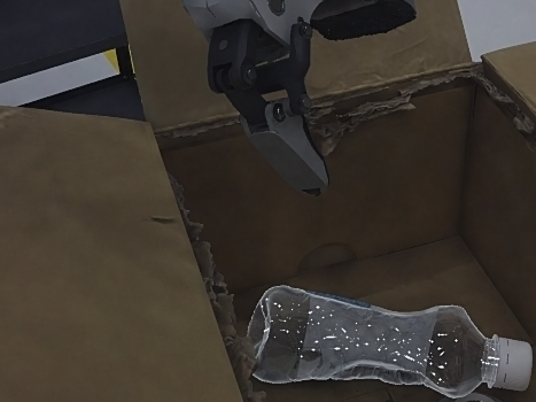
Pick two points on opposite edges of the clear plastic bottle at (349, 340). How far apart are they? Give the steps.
True span ≈ 15.5 cm
Edge pixels: (248, 332), (499, 352)
Span in the image = sqrt((499 - 248)^2 + (352 - 332)^2) = 252 px
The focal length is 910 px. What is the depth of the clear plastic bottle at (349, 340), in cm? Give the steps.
Depth = focal length * true span / span in the image = 910 * 15.5 / 252 = 56.0 cm
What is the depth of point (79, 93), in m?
2.136
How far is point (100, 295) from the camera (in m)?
0.425
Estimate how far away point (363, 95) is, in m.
0.608
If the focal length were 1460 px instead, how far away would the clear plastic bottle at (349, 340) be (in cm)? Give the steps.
Depth = focal length * true span / span in the image = 1460 * 15.5 / 252 = 89.8 cm
